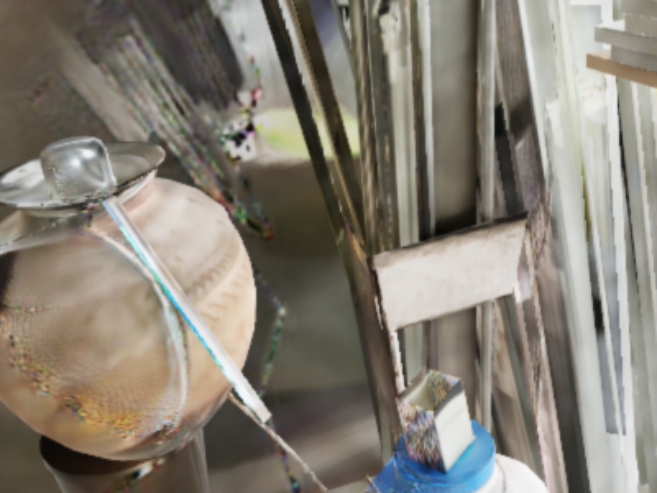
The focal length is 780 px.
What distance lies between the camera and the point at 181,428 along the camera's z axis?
102.1 centimetres

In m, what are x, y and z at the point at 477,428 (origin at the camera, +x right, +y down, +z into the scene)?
(0.207, 0.253, 1.091)

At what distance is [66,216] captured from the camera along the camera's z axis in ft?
3.068

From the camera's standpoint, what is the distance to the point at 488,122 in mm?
1057

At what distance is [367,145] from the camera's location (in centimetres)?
111.2

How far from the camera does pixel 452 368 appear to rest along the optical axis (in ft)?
4.117

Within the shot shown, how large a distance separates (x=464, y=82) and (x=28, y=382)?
65.8 centimetres

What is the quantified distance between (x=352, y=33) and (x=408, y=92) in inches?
4.33

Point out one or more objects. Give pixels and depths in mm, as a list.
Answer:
- silver disc lid (15, 179): 1025 mm

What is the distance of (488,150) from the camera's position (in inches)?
42.39

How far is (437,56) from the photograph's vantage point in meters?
1.006

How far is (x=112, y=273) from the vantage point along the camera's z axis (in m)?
0.899

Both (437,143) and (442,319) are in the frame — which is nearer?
(437,143)

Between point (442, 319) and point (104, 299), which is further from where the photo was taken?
point (442, 319)

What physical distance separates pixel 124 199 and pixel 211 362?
0.741 feet

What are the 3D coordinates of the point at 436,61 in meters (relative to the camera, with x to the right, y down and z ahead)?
(0.140, -0.240, 1.008)

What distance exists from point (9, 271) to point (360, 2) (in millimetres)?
542

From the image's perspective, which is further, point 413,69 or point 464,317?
point 464,317
